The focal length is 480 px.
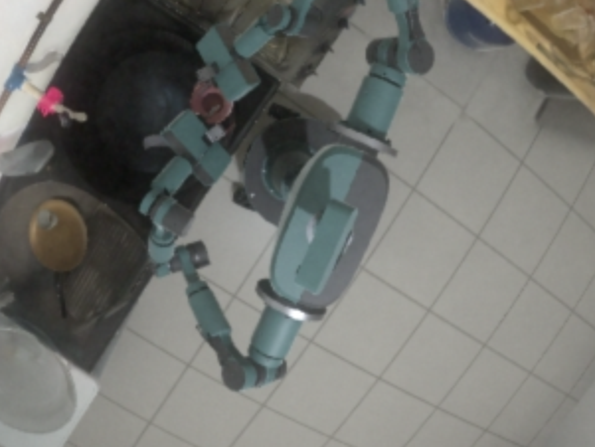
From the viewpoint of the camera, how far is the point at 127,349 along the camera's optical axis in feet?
7.57

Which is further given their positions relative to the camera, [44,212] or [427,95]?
[427,95]

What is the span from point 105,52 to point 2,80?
0.39 metres

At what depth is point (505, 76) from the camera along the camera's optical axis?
86.82 inches

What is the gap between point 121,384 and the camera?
2351 mm

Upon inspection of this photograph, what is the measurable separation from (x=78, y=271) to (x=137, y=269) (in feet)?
0.88

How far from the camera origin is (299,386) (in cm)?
246.3

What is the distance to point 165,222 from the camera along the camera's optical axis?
2.865 feet

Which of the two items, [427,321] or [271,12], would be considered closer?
[271,12]

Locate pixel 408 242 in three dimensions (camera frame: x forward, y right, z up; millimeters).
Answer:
(2341, 549, -99)

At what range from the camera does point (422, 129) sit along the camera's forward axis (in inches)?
87.28

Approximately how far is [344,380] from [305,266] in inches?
75.21

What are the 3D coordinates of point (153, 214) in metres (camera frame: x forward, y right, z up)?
(0.872, -0.271, 0.013)

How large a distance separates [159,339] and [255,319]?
19.79 inches

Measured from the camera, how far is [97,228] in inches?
56.34

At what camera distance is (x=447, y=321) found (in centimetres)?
247.9

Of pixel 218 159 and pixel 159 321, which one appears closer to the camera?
pixel 218 159
